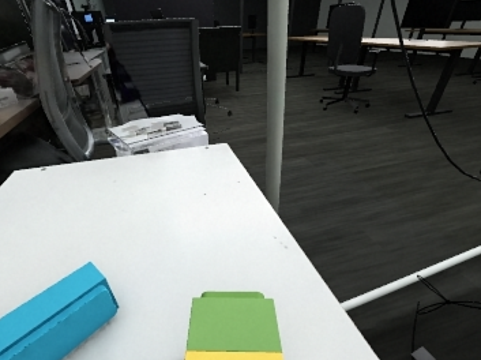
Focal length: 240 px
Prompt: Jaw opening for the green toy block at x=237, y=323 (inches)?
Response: 1

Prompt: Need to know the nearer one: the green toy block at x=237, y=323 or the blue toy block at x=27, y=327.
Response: green toy block

